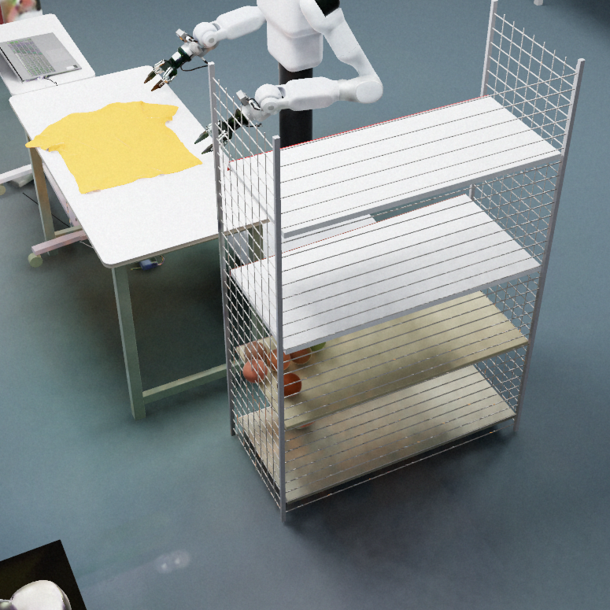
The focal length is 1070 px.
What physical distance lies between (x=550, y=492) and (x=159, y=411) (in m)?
1.42

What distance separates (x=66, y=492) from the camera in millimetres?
3677

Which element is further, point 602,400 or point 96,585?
point 602,400

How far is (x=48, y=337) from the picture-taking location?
168.19 inches

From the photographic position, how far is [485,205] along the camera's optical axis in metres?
4.97

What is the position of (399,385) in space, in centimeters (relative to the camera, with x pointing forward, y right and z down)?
(344.8, 30.2, 25.6)

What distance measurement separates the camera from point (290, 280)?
10.966ft

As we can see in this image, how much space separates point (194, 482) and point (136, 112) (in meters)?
1.43

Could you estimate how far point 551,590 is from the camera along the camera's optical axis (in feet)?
11.10

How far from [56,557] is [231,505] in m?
1.07

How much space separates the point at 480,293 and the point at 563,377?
0.57 m

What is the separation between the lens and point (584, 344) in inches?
167.10

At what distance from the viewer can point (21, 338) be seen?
13.992 feet

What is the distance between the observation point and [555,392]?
13.263 feet

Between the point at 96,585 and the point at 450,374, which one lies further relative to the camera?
the point at 450,374

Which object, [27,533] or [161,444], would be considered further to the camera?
[161,444]

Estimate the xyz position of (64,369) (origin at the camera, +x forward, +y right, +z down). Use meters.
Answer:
(4.132, -0.924, 0.247)
